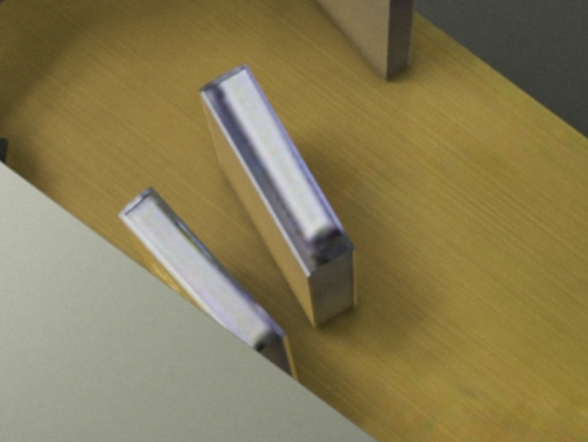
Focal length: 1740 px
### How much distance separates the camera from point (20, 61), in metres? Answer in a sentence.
Point (20, 61) has a depth from the camera of 1.70 metres.

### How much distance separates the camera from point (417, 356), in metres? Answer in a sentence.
Point (417, 356) has a depth from the camera of 1.62 metres.

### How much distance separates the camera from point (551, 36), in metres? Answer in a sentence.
Point (551, 36) has a depth from the camera of 2.47 metres.

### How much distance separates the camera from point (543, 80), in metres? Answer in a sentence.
Point (543, 80) has a depth from the camera of 2.45 metres.

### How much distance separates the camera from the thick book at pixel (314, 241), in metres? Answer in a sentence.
The thick book at pixel (314, 241) has a depth from the camera of 1.40 metres.

